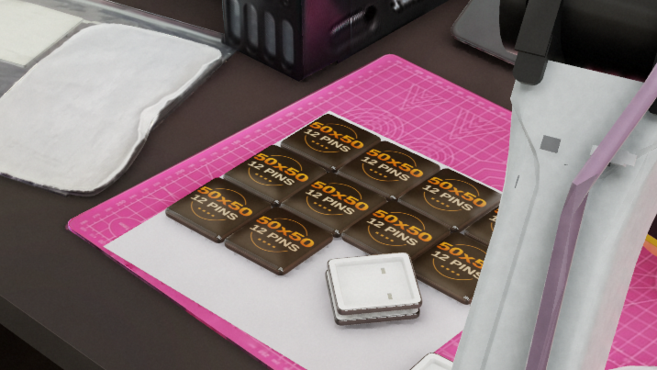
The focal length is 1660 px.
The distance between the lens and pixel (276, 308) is 982mm.
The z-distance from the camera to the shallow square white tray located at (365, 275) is 990mm.
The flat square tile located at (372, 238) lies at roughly 1027mm from the camera.
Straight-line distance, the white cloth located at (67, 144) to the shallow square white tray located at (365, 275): 255mm.
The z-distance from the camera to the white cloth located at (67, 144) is 1127mm.
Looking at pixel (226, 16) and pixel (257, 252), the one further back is pixel (226, 16).
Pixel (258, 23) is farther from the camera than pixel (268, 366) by 258mm.
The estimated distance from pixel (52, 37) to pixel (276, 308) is 372mm.
